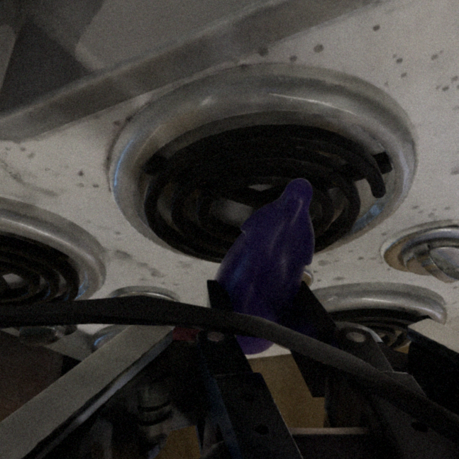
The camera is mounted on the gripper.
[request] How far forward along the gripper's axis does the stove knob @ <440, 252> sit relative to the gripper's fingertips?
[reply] 7.5 cm
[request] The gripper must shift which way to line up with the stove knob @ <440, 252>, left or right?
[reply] right
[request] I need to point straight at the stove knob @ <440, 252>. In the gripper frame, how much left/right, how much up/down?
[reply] 11.3 cm to the right, then 1.2 cm down
